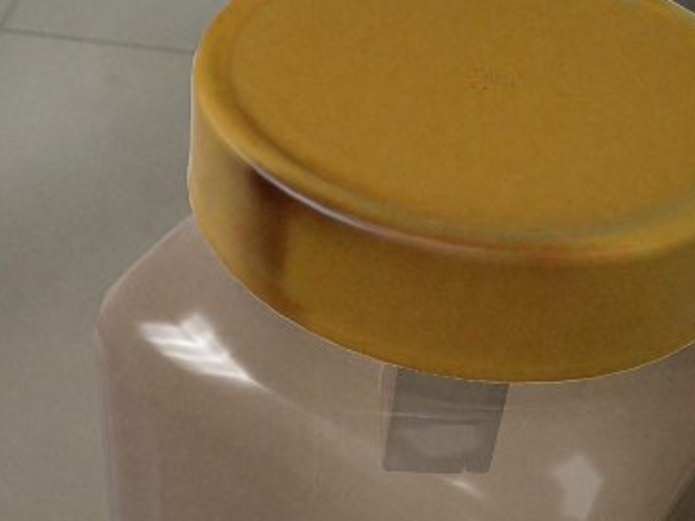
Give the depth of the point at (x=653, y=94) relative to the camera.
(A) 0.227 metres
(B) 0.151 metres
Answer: (B)
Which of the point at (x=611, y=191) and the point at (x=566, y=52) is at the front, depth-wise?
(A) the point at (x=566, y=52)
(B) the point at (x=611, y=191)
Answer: (B)
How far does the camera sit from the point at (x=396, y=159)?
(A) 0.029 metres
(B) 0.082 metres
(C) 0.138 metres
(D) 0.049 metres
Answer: (C)
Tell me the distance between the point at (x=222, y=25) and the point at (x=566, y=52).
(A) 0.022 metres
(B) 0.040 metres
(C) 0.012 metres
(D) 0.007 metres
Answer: (B)
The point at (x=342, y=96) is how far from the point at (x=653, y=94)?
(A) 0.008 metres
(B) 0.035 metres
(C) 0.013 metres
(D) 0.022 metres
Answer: (B)
